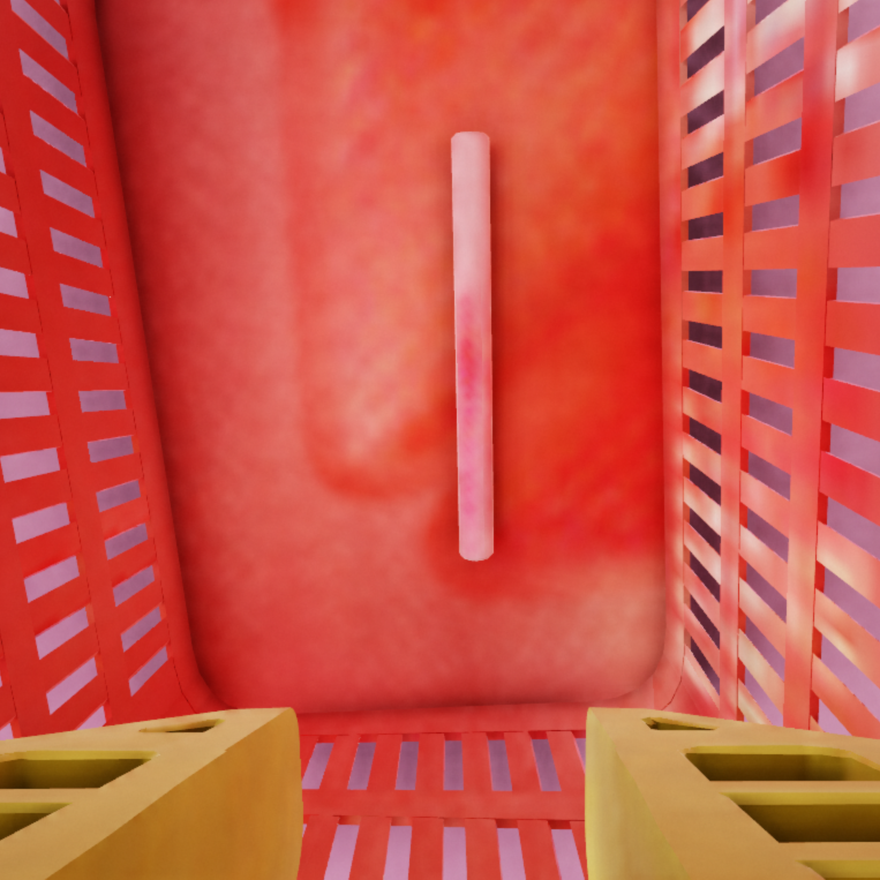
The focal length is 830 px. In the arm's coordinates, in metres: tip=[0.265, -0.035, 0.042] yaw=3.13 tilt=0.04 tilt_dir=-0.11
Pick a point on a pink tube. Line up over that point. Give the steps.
Pink tube: pixel (479, 318)
Going straight down, the gripper lands at: (488, 491)
Gap right in the image ≈ -0.001 m
Gap up in the image ≈ 0.034 m
Image right, in the arm's axes = (cos(yaw), sin(yaw)) = (cos(3.13), sin(3.13)) = (-1.000, 0.012)
Image up, in the arm's axes = (-sin(yaw), cos(yaw)) = (-0.012, -1.000)
Move = gap right × image right + gap up × image up = -0.001 × (-1.000, 0.012) + 0.034 × (-0.012, -1.000) = (0.001, -0.034) m
New position = tip + move = (0.265, -0.035) + (0.001, -0.034) = (0.266, -0.069) m
Length of the move = √(0.001² + (-0.034)²) = 0.034 m
Lined up before the move (within 0.02 m)? 0.034 ≥ 0.02, so no
